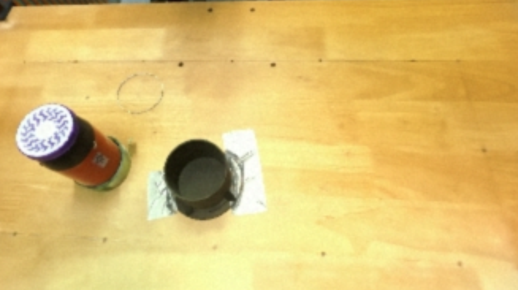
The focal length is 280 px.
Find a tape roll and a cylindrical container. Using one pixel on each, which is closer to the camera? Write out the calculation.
Tape roll: at (111, 184), depth ≈ 39.5 cm
Cylindrical container: at (87, 149), depth ≈ 32.5 cm
Depths: 32.5 < 39.5
Closer: cylindrical container
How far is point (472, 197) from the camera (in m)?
0.362
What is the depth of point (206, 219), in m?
0.378
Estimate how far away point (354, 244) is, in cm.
35.3
